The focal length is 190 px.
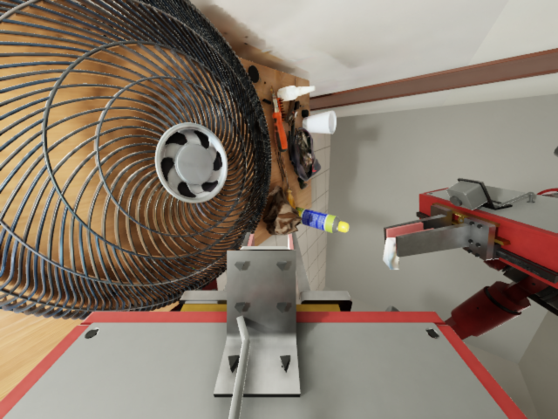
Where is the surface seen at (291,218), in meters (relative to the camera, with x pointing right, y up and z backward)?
(0.040, -0.029, -0.608)

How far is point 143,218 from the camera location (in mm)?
358

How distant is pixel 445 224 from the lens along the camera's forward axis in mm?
230

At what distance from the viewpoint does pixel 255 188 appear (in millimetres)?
449

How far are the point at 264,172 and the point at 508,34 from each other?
818 mm

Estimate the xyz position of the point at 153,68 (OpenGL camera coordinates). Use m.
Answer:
(-0.218, 0.243, -0.334)

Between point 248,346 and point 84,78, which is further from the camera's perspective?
point 84,78

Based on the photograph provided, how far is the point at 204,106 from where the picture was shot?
1.019ft

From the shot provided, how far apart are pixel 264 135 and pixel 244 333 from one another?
0.458 meters

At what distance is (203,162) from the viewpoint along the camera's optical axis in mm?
315

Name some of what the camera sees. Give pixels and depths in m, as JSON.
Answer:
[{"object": "crumpled cloth rag", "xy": [282, 214], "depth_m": 0.596}, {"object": "dark purple pouch", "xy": [294, 155], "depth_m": 0.699}, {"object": "white tall cup", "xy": [321, 125], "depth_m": 0.707}, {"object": "black fan", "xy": [196, 175], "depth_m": 0.309}]

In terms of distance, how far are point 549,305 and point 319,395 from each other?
26.62 inches

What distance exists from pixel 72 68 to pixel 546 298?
849mm

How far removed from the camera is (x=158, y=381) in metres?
0.065

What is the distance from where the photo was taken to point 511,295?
44.4 cm

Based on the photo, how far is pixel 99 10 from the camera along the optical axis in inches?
8.27

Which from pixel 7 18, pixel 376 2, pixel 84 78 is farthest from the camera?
pixel 376 2

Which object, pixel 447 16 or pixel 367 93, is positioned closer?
pixel 447 16
